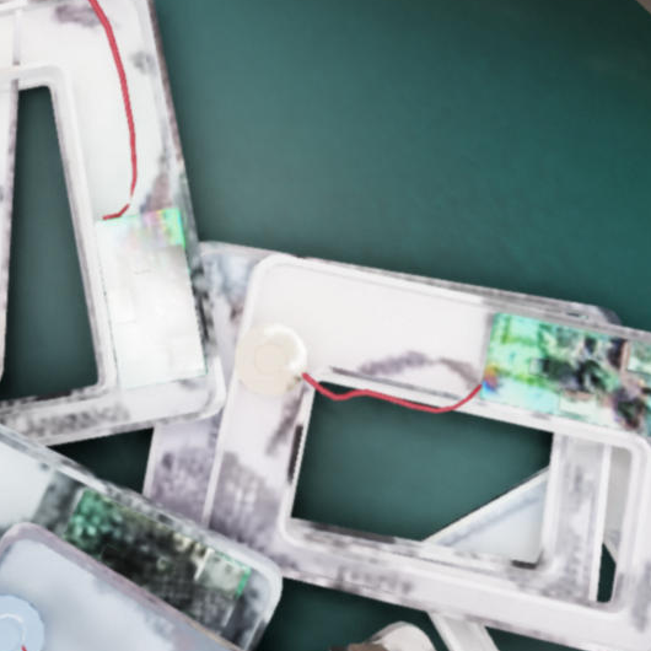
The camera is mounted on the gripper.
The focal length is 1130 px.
(1) More than 18 centimeters between the camera and pixel 87,340?
Solution: yes
(2) Judging from the image, how far is pixel 200,127 from pixel 421,458? Roughly is fine.
Solution: approx. 9 centimeters
(3) what's the real distance pixel 313,170 to pixel 380,502
Roughly is fine.
Solution: approx. 7 centimeters
(4) Straight-line distance, pixel 265,346 to pixel 523,346? Roughly is fine.
Solution: approx. 5 centimeters
(5) What's the camera's distance to pixel 265,346? Roughly is fine.
Solution: approx. 23 centimeters
(6) What's the distance to pixel 380,502 from the camera position? Roughly is fine.
Solution: approx. 25 centimeters
